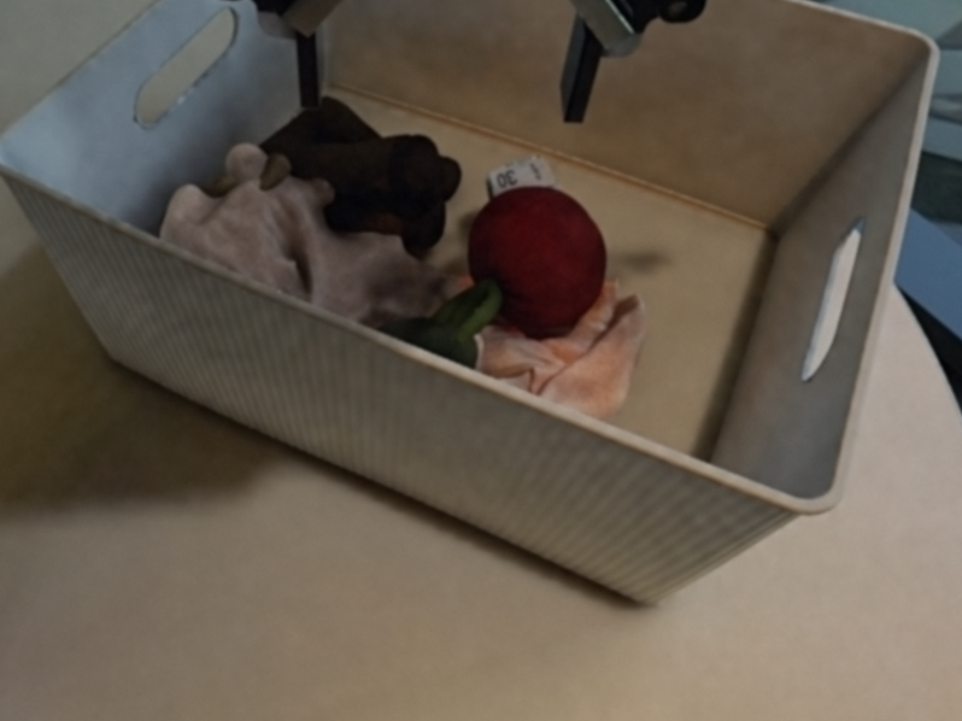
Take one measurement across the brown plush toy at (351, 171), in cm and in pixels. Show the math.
Real span ≈ 11.8 cm
Edge pixels: (268, 137), (446, 210)
Span in the image = √((446 - 268)² + (210 - 137)²) = 192 px
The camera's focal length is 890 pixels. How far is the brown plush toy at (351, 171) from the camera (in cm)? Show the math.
Distance from the camera = focal length · real span / span in the image = 890 · 11.8 / 192 = 54.7 cm
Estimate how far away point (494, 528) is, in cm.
45.3
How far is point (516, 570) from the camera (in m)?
0.453
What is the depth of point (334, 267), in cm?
49.4
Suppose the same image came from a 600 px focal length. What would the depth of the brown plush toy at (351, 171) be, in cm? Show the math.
Distance from the camera = focal length · real span / span in the image = 600 · 11.8 / 192 = 36.9 cm
